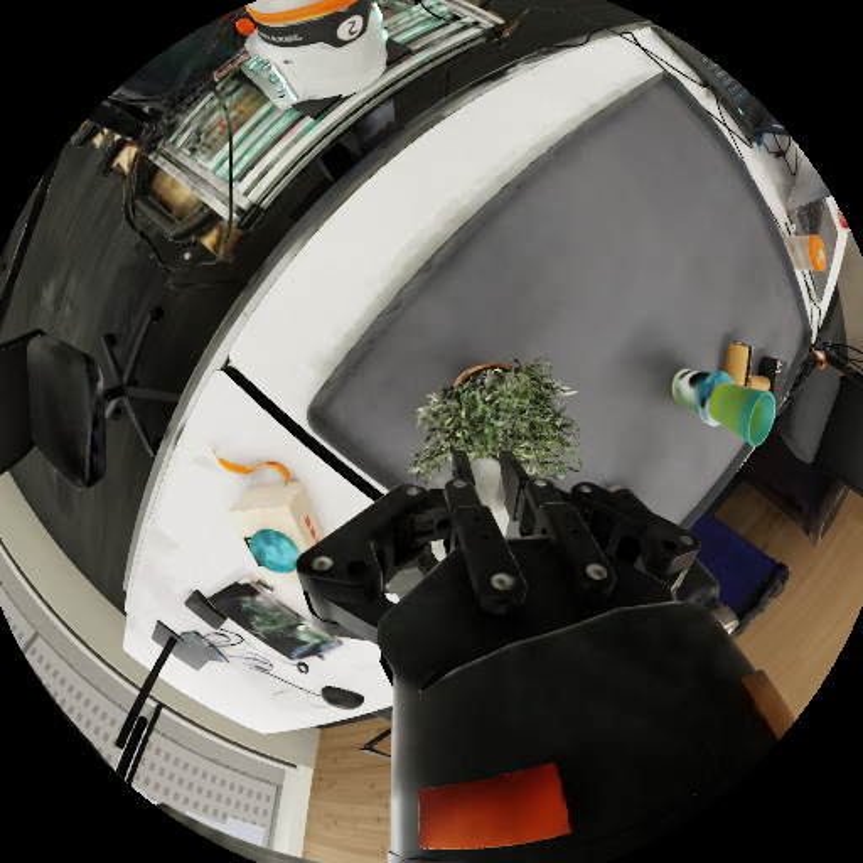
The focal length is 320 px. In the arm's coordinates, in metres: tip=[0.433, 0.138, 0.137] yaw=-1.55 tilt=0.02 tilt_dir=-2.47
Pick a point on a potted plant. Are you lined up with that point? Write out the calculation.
Potted plant: pixel (486, 428)
Where the gripper would land: (454, 401)
Error right in the image ≈ 0.019 m
Error up in the image ≈ -0.006 m
Image right, in the arm's axes = (cos(yaw), sin(yaw)) = (cos(-1.55), sin(-1.55)) = (0.021, -1.000)
Image up, in the arm's axes = (-sin(yaw), cos(yaw)) = (1.000, 0.021)
Move = error right × image right + error up × image up = 0.019 × (0.021, -1.000) + (-0.006) × (1.000, 0.021) = (-0.006, -0.019) m
New position = tip + move = (0.433, 0.138) + (-0.006, -0.019) = (0.427, 0.119) m
Distance to move = √((-0.006)² + (-0.019)²) = 0.01992 m
Lined up (within 0.02 m)? 0.01992 < 0.02, so yes
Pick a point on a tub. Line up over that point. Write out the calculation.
Tub: pixel (737, 413)
Where the gripper would land: (454, 401)
Error right in the image ≈ 0.317 m
Error up in the image ≈ 0.021 m, ignoring height (the point only appears below the landing spot because of the viewpoint)
Image right, in the arm's axes = (cos(yaw), sin(yaw)) = (cos(-1.55), sin(-1.55)) = (0.021, -1.000)
Image up, in the arm's axes = (-sin(yaw), cos(yaw)) = (1.000, 0.021)
Move = error right × image right + error up × image up = 0.317 × (0.021, -1.000) + 0.021 × (1.000, 0.021) = (0.028, -0.317) m
New position = tip + move = (0.433, 0.138) + (0.028, -0.317) = (0.461, -0.179) m
Distance to move = √(0.028² + (-0.317)²) = 0.318 m
Lined up already (within 0.02 m)? 0.318 ≥ 0.02, so no
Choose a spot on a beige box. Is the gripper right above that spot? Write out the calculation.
Beige box: pixel (277, 511)
Where the gripper would land: (454, 401)
Error right in the image ≈ -0.204 m
Error up in the image ≈ -0.143 m
Image right, in the arm's axes = (cos(yaw), sin(yaw)) = (cos(-1.55), sin(-1.55)) = (0.021, -1.000)
Image up, in the arm's axes = (-sin(yaw), cos(yaw)) = (1.000, 0.021)
Move = error right × image right + error up × image up = -0.204 × (0.021, -1.000) + (-0.143) × (1.000, 0.021) = (-0.147, 0.201) m
New position = tip + move = (0.433, 0.138) + (-0.147, 0.201) = (0.286, 0.339) m
Distance to move = √((-0.147)² + 0.201²) = 0.249 m
Lined up (within 0.02 m)? 0.249 ≥ 0.02, so no
